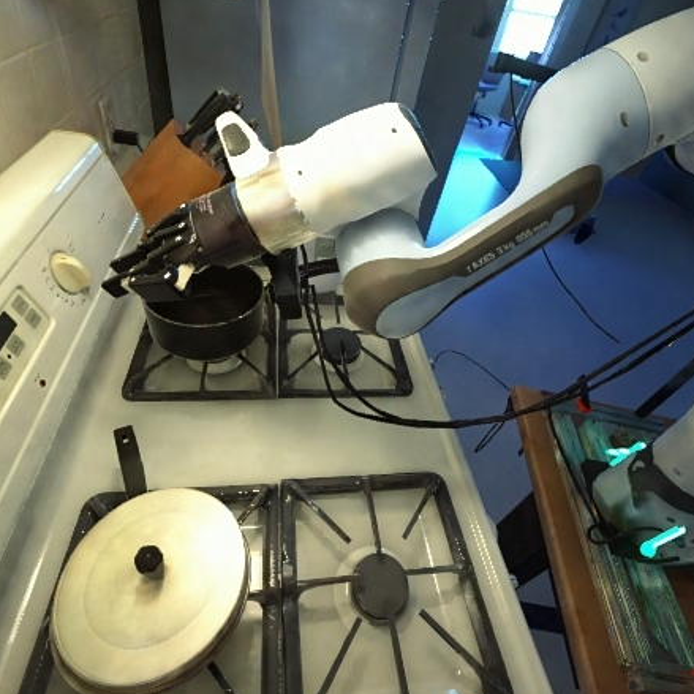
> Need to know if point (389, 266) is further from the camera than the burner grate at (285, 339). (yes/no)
no
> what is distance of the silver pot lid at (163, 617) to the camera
33.6 cm
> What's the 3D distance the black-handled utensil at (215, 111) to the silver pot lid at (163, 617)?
78.4 cm
